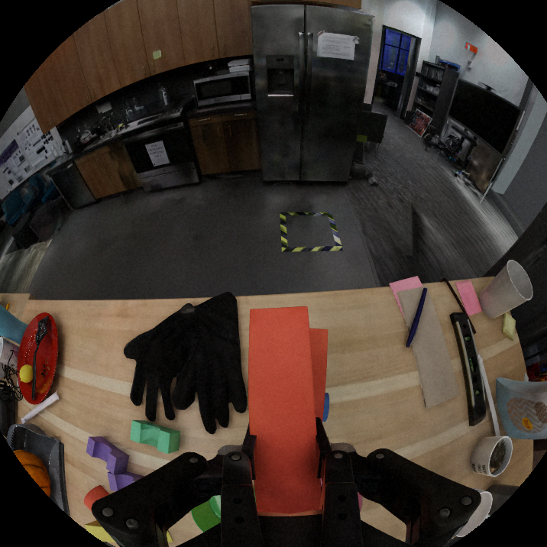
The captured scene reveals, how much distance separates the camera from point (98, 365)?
12.89 inches

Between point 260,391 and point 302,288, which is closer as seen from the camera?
point 260,391

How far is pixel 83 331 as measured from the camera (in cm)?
36.9

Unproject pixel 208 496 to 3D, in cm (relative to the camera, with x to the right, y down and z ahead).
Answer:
(-3.1, 10.4, 6.2)

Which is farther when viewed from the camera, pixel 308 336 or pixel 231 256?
pixel 231 256

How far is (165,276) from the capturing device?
1603 millimetres

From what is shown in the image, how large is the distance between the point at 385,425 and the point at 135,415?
426mm

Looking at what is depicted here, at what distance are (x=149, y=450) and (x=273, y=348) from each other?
0.357m

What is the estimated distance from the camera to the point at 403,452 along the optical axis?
0.227 metres

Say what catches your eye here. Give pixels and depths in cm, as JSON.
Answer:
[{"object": "black spirit level", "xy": [467, 348], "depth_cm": 29.0}, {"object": "white cup", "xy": [507, 290], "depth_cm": 26.2}, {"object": "flat rectangular strip", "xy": [431, 373], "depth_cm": 29.2}, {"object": "long red block", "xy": [294, 490], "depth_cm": 7.6}, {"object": "green block", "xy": [141, 433], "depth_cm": 23.8}, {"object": "black glove", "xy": [216, 372], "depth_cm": 31.7}]

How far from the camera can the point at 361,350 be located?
0.335m

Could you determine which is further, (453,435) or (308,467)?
(453,435)

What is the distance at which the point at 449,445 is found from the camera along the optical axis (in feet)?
0.692

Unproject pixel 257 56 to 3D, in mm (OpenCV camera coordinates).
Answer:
(-134, -1639, 1086)

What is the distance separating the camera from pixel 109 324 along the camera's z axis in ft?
1.242

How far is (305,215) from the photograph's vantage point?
1.941m

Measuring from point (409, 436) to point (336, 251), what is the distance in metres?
1.531

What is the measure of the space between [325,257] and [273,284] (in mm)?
459
